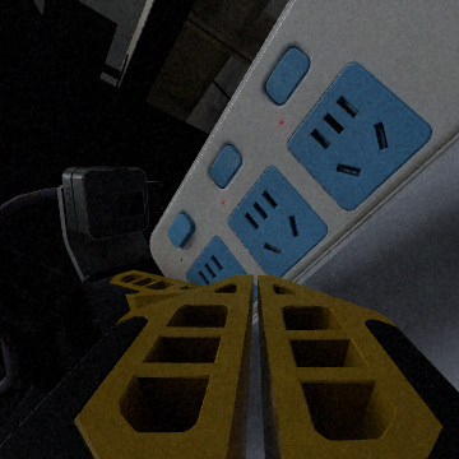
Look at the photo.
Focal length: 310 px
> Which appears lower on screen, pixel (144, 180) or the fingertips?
The fingertips.
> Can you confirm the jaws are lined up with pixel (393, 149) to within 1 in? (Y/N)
N.
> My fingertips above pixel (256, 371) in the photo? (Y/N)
Y.
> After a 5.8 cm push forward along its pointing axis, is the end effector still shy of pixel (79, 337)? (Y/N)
N.
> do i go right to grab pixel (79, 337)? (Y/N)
N.
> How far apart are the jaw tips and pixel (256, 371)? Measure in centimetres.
Approximately 18.5 cm.
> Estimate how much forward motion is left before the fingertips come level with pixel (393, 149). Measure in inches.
Approximately 0.9 in.
